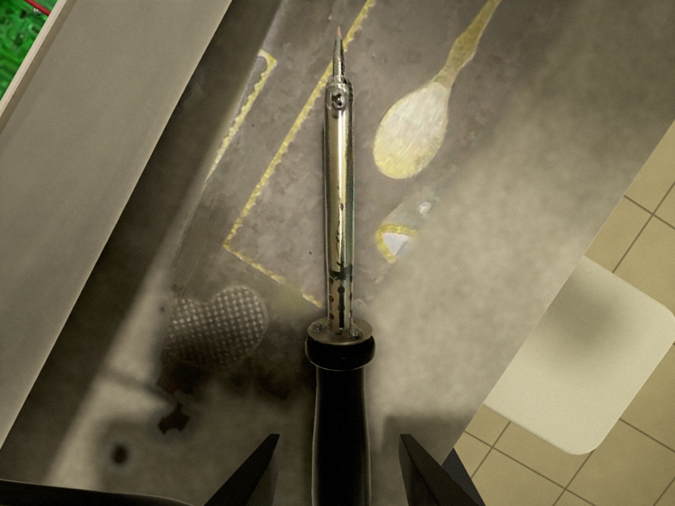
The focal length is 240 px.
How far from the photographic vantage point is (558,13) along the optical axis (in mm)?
96

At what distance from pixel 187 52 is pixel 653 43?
17.4 cm

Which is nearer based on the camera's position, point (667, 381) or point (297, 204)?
point (297, 204)

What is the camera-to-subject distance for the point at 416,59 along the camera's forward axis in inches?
3.80

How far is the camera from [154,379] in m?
0.106

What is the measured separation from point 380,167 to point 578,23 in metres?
0.096

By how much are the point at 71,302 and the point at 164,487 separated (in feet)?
0.312

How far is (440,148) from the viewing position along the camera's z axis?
0.326 ft

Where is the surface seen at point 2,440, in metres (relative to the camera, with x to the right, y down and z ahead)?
(-0.122, 0.068, 0.088)

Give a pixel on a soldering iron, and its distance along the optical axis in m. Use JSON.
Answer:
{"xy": [345, 444], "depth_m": 0.085}

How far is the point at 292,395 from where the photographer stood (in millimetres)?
107

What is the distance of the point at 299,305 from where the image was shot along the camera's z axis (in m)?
0.104

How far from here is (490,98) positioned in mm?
98

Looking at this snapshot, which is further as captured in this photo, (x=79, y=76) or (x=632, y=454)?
(x=632, y=454)

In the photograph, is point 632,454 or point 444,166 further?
point 632,454

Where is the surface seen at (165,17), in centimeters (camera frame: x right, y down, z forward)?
(-4.2, -5.7, 5.9)

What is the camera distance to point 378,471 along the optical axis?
0.111 metres

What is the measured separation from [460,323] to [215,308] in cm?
10.6
